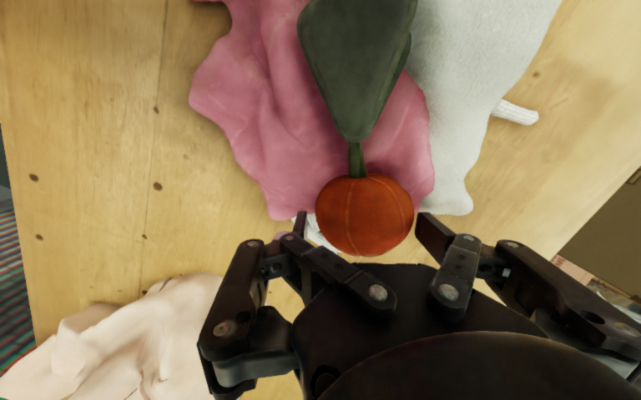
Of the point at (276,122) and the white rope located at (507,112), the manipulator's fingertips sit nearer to the point at (276,122).
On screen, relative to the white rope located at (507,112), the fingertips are lower.
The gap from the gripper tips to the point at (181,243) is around 8.4 inches.
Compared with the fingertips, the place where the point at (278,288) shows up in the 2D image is lower.
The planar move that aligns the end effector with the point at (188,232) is 7.3 inches to the left and 1.8 inches down.
